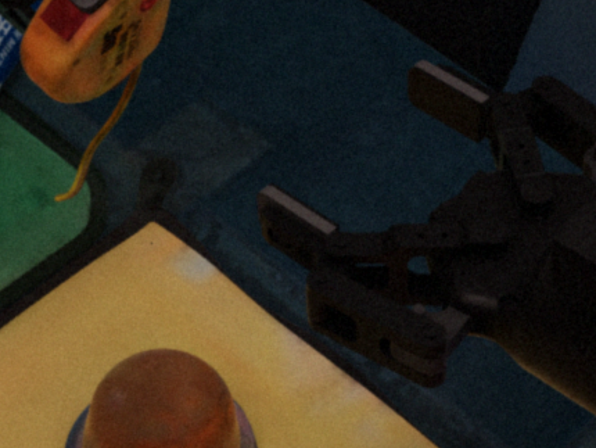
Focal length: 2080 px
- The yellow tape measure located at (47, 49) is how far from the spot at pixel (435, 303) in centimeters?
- I get 20 cm.
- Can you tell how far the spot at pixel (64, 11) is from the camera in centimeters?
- I'd say 86 cm.
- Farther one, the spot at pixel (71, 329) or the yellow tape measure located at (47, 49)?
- The spot at pixel (71, 329) is the more distant one.
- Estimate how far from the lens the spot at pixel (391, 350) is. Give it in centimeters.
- Roughly 78 cm.
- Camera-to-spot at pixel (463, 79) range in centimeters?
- About 86 cm.
